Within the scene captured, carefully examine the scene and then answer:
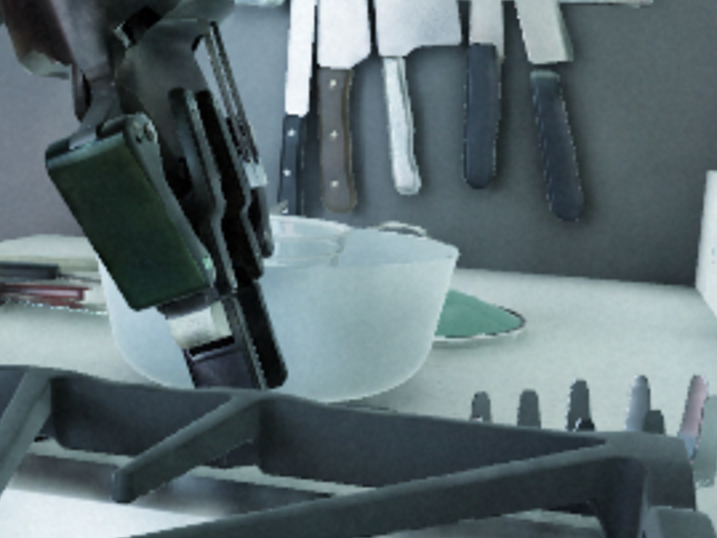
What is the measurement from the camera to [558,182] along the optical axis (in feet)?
3.045

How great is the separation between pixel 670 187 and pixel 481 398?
61.1 centimetres

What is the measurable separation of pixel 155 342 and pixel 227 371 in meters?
0.121

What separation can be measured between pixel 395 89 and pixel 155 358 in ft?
1.767

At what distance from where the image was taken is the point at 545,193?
3.122 feet

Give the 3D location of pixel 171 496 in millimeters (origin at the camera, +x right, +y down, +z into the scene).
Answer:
(-56, 69, 315)

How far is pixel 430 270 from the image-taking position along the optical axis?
1.537 ft

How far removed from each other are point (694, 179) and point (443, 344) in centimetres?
41.2

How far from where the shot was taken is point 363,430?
0.998 feet

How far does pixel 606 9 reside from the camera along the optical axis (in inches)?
36.31

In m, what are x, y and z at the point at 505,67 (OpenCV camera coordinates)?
(0.128, -0.177, 0.946)

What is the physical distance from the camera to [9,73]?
1.052m

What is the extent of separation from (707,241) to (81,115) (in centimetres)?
66.8

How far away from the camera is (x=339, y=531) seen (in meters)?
0.225

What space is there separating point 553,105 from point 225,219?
1.952 feet

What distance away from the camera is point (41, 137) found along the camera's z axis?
1.053 meters

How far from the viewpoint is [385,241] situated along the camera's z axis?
0.585 meters

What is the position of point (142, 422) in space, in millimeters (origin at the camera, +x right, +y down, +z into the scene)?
(-66, 47, 317)
